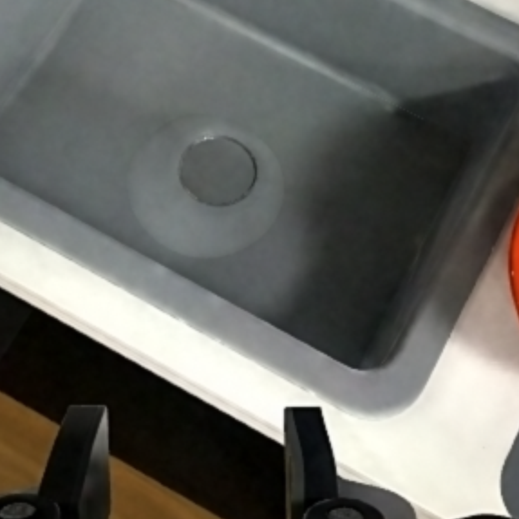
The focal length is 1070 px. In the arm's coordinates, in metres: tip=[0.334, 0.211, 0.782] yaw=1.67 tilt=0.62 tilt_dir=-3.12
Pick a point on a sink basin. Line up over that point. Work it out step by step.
Sink basin: at (66, 103)
Spot straight below the gripper: below the image
Error right in the image ≈ -0.067 m
Error up in the image ≈ 0.210 m
Image right, in the arm's axes = (cos(yaw), sin(yaw)) = (cos(1.67), sin(1.67)) = (-0.099, 0.995)
Image up, in the arm's axes = (-sin(yaw), cos(yaw)) = (-0.995, -0.099)
Move = error right × image right + error up × image up = -0.067 × (-0.099, 0.995) + 0.210 × (-0.995, -0.099) = (-0.202, -0.087) m
New position = tip + move = (0.334, 0.211) + (-0.202, -0.087) = (0.132, 0.124) m
Length of the move = √((-0.202)² + (-0.087)²) = 0.220 m
Lined up already (within 0.02 m)? 0.220 ≥ 0.02, so no
